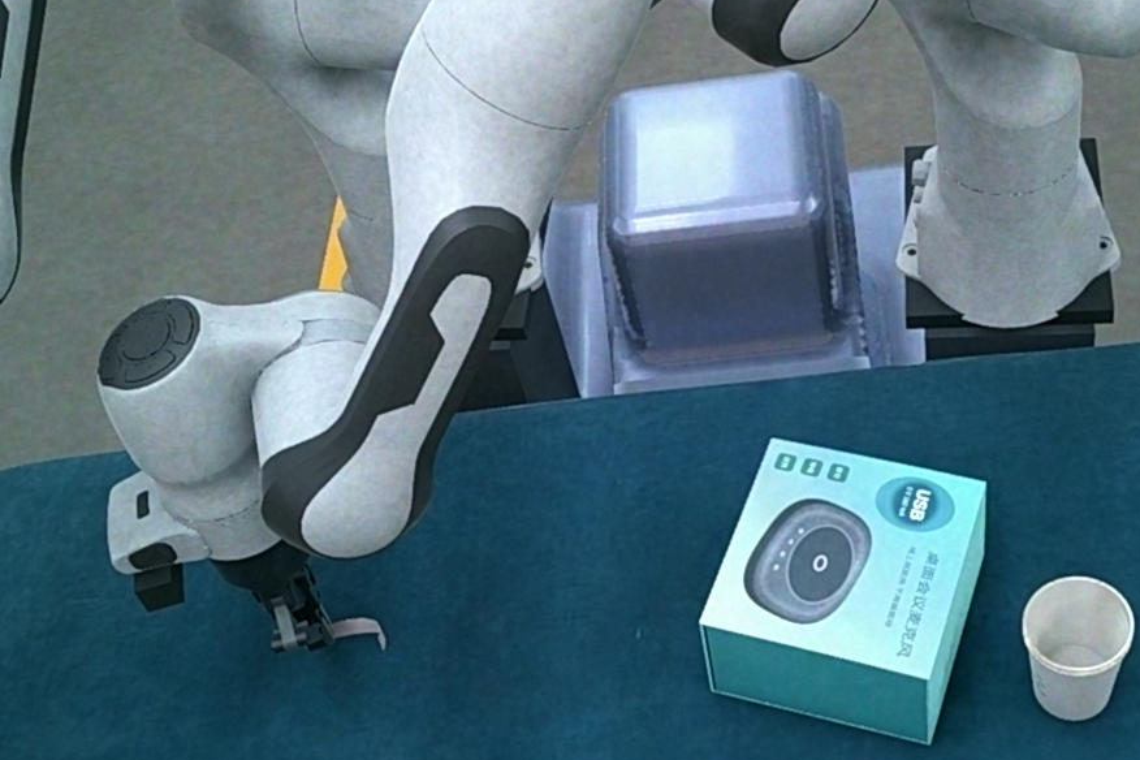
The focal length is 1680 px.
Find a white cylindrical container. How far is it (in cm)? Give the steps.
Pixel: (1087, 642)
Edges: (1078, 577), (1078, 719)
Span in the image = 719 − 577 = 142 px
Actual span ≈ 10.3 cm
Depth = focal length × actual span / span in the image = 1680 × 10.3 / 142 = 121.9 cm
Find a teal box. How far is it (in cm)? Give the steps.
Pixel: (853, 543)
Edges: (810, 715), (873, 458)
Span in the image = √((873 − 810)² + (715 − 458)²) = 265 px
Actual span ≈ 18.9 cm
Depth = focal length × actual span / span in the image = 1680 × 18.9 / 265 = 119.8 cm
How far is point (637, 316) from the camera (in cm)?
158.8
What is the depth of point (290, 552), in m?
1.14
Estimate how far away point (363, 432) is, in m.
0.95
